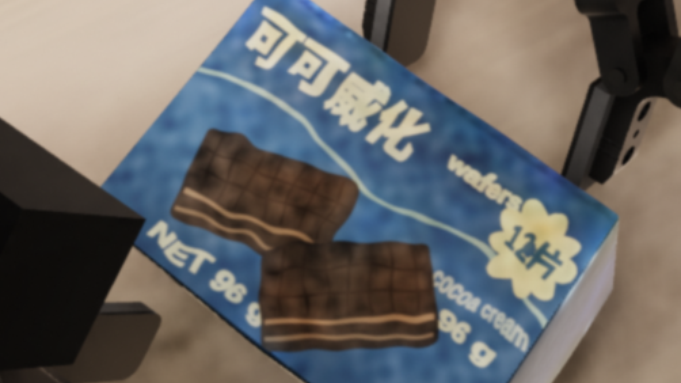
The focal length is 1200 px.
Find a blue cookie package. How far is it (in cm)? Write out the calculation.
Position in the image: (342, 236)
Opposite edges: (182, 86), (557, 373)
Size in pixels = √((557 - 182)² + (373 - 86)²) = 472 px
Real size ≈ 13.2 cm
Depth = focal length × real size / size in pixels = 1200 × 13.2 / 472 = 33.6 cm
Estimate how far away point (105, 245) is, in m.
0.172
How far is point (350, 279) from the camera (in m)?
0.315
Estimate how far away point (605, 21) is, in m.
0.315
